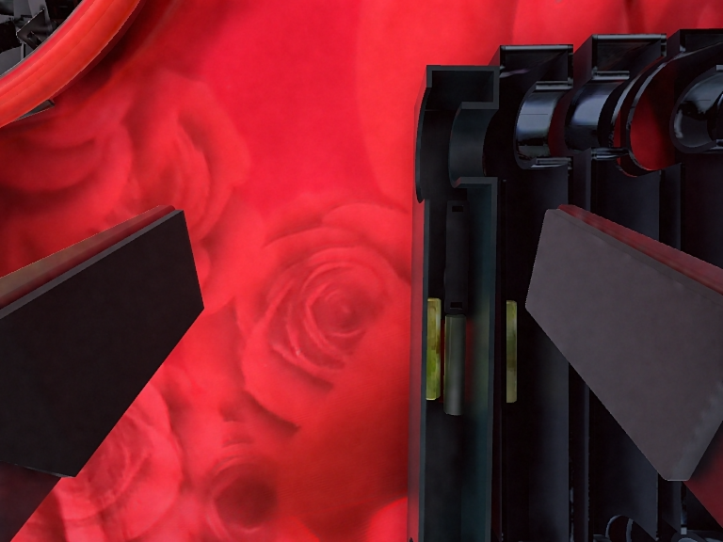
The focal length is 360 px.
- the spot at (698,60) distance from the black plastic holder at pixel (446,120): 8.7 cm.
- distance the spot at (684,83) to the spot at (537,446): 14.4 cm.
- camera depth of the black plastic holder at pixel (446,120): 13.9 cm.
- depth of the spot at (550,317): 8.7 cm.
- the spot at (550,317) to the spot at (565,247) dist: 1.8 cm.
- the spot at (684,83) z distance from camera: 13.3 cm.
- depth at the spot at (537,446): 13.2 cm.
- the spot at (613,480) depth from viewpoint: 13.0 cm.
